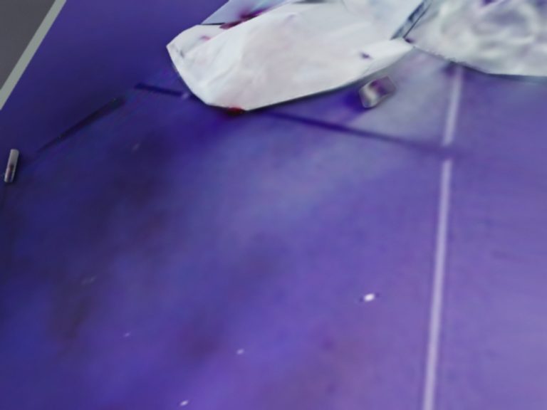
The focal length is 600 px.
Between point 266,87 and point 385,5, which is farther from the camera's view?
point 385,5

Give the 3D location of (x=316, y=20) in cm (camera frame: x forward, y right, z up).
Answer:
(110.0, 7.9, 33.6)

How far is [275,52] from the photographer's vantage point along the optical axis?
40.95 inches

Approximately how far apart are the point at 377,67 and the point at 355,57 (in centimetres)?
4.9

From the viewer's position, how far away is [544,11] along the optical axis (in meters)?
1.121

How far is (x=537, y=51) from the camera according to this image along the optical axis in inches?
42.64

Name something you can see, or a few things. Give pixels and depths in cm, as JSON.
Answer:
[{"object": "white plastic bag", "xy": [263, 50], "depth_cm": 103.9}, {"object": "small grey cylinder", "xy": [11, 172], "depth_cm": 95.4}]

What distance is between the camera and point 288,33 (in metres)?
1.057

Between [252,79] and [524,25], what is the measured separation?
0.515m

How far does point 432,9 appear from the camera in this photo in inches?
46.11

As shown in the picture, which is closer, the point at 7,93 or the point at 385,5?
the point at 7,93

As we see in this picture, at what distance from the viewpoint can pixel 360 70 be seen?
1055mm

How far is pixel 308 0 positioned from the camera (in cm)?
116.9

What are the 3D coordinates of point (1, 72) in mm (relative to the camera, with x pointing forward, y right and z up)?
(2062, -929, 454)

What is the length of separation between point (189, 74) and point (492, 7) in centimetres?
59.1

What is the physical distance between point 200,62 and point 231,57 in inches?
2.36

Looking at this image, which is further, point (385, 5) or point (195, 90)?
point (385, 5)

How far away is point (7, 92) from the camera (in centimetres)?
104.9
